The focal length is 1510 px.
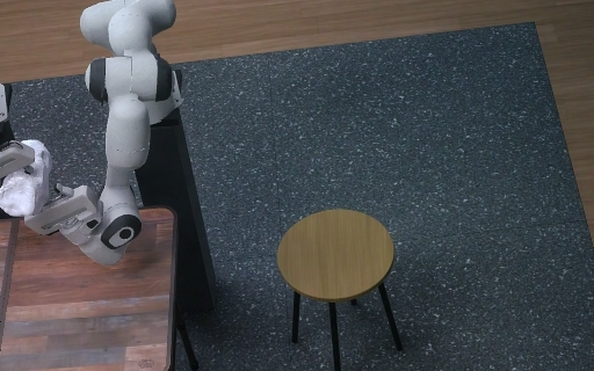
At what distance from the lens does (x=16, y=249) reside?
13.581 ft

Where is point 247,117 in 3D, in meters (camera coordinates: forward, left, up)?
(5.420, 0.177, 0.244)

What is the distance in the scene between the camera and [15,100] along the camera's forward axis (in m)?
5.61

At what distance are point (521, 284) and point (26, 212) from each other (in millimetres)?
1777

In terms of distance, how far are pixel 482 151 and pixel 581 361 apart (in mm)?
935

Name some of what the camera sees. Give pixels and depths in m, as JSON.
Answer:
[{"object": "stool", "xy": [319, 249], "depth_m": 4.374}]

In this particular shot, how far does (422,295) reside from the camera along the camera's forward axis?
4.79 m

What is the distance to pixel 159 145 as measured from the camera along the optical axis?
4.28m

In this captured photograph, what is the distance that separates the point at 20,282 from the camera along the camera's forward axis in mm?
4058

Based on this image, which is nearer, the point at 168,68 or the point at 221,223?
the point at 168,68

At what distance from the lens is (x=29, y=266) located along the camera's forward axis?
4094mm

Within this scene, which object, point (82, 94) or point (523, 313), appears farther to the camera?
point (82, 94)

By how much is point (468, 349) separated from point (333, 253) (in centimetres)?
58.5

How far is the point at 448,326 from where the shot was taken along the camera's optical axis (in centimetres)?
469.5

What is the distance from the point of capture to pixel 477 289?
4.78 meters

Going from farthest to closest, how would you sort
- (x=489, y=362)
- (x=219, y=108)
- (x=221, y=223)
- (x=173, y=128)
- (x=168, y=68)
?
(x=219, y=108) → (x=221, y=223) → (x=489, y=362) → (x=173, y=128) → (x=168, y=68)

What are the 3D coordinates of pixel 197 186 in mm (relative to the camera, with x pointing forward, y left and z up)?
(5213, 343, -2)

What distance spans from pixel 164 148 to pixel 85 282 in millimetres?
481
